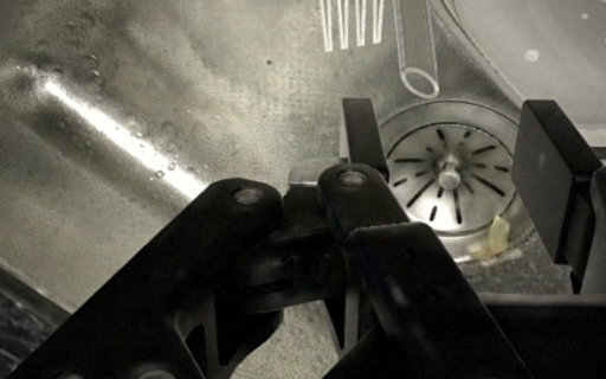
distance from camera to point (172,336)?
Options: 0.047 metres | 0.088 metres
0.088 metres
distance from camera to the clear straw @ (414,65)?
Options: 0.197 metres | 0.291 metres
0.197 metres
distance from camera to the fork @ (326,13)?
Options: 0.238 metres | 0.467 metres | 0.122 metres
0.238 metres
distance from camera to point (384,29)?
Options: 0.260 metres | 0.387 metres | 0.175 metres
0.387 metres
